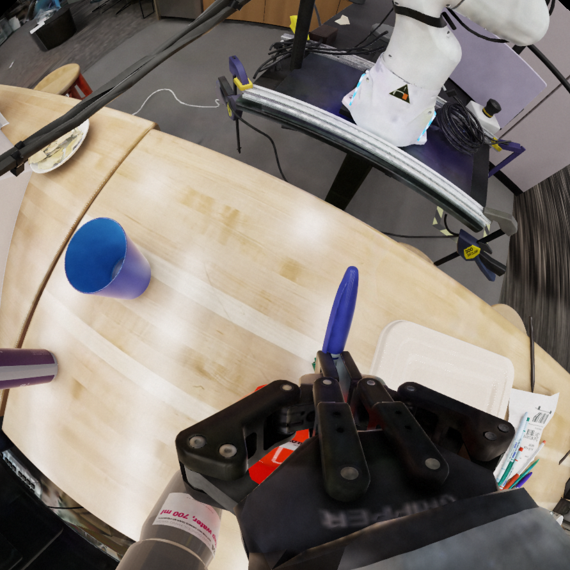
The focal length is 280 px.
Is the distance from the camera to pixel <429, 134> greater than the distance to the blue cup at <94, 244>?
Yes.
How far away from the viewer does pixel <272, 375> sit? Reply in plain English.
The depth is 12.5 inches.
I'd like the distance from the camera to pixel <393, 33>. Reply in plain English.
Its depth is about 10.4 inches.
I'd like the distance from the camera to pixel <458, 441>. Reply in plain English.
Around 3.7 inches.
